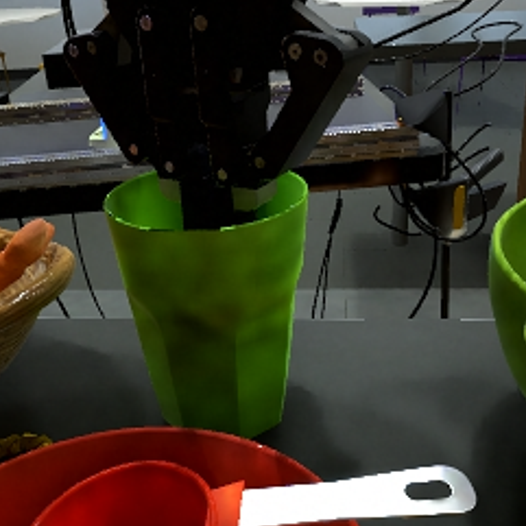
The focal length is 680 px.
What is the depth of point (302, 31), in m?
0.23
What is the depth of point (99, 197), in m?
0.70
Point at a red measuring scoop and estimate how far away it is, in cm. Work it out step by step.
Location: (156, 505)
Edge pixels: (41, 513), (467, 513)
Size in the image = 467 - 41 = 426 px
Real size ~ 13.0 cm
Distance from the camera = focal length * real size / size in the image = 680 * 13.0 / 426 = 20.8 cm
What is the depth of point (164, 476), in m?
0.22
